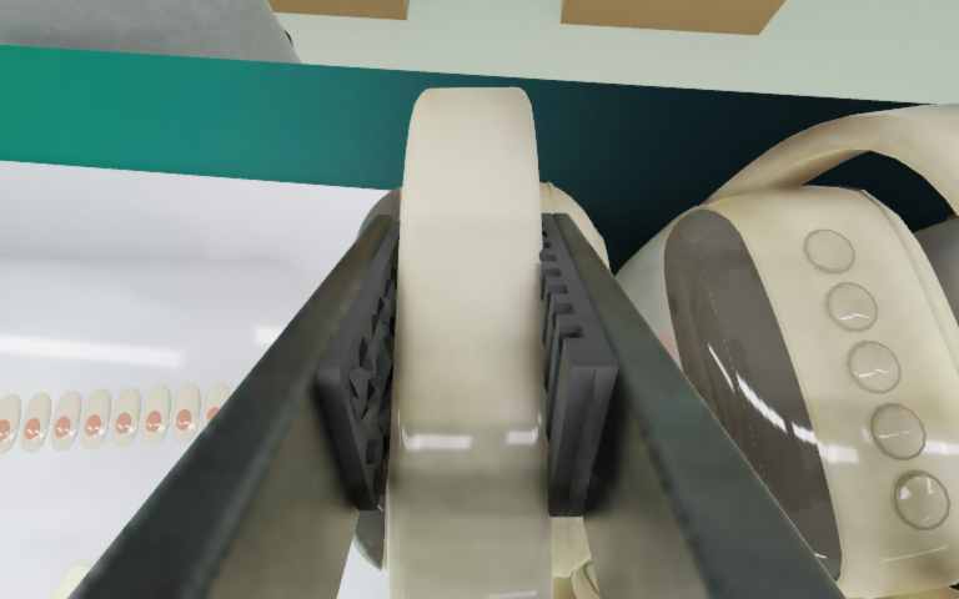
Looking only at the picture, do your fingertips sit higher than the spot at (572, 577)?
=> Yes.
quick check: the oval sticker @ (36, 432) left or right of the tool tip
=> Left for the oval sticker @ (36, 432).
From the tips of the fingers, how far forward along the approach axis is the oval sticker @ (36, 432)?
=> About 0.045 metres, forward only.
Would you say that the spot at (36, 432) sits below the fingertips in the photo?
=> Yes.
